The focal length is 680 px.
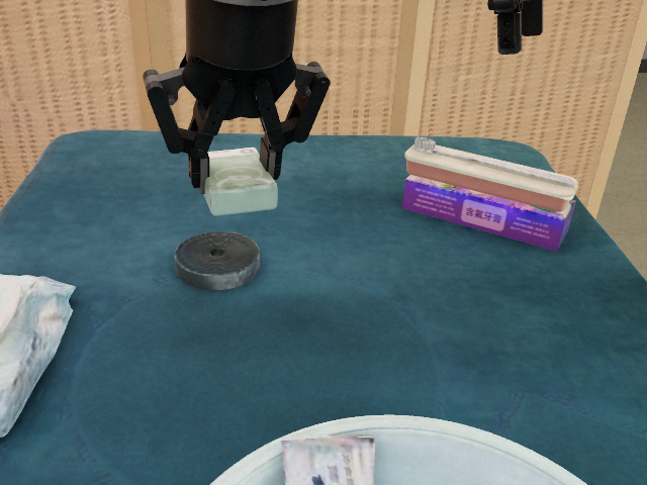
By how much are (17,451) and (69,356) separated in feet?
0.338

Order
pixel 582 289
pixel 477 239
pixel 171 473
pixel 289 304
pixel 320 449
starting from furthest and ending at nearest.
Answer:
pixel 477 239 → pixel 582 289 → pixel 289 304 → pixel 171 473 → pixel 320 449

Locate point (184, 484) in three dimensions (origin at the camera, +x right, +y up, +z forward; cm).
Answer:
(-9.5, -16.5, 46.2)

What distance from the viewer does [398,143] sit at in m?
1.001

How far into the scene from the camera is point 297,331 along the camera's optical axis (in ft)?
2.001

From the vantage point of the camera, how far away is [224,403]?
52.9cm

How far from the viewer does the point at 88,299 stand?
638 mm

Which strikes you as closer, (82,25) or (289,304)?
(289,304)

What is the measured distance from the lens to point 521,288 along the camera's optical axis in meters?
0.686

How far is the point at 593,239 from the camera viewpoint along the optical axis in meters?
0.779

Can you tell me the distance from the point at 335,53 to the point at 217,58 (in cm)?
93.9

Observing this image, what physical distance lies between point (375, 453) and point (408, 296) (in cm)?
27.6

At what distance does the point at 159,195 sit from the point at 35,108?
0.620 metres

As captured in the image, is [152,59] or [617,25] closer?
[152,59]

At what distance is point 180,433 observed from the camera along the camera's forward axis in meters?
0.500

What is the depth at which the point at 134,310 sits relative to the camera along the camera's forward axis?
0.626 meters

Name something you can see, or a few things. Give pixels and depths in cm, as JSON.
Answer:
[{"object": "round disc", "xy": [237, 263], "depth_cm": 67.0}, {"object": "toothbrush case", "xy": [552, 204], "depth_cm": 74.1}, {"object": "white toothbrush", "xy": [420, 146], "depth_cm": 80.2}]

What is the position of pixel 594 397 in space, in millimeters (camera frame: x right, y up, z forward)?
(222, -127, 553)
